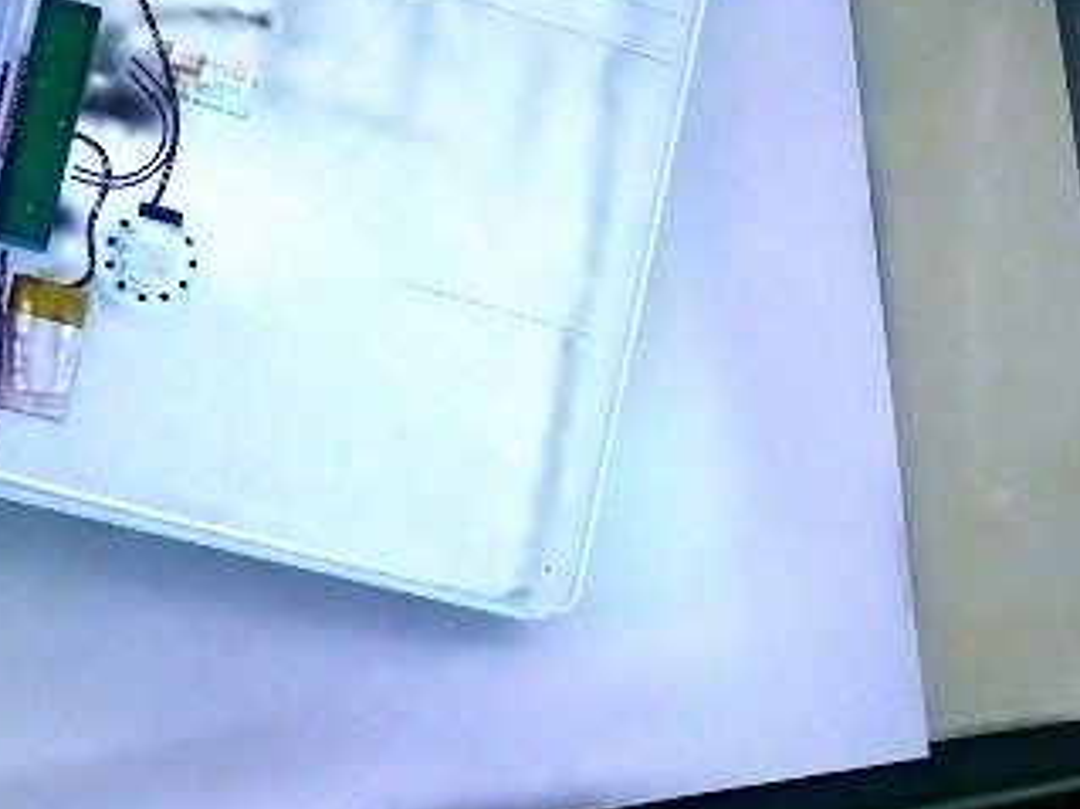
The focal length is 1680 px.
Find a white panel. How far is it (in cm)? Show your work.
Position in the image: (367, 89)
Edges: (10, 66), (663, 204)
Size in the image = √((663 - 10)² + (204 - 66)²) = 667 px
Actual size ≈ 18.7 cm
Depth = focal length · actual size / size in the image = 1680 · 18.7 / 667 = 47.1 cm
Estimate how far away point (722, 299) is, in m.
0.53
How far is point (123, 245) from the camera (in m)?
0.45
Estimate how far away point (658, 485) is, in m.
0.52
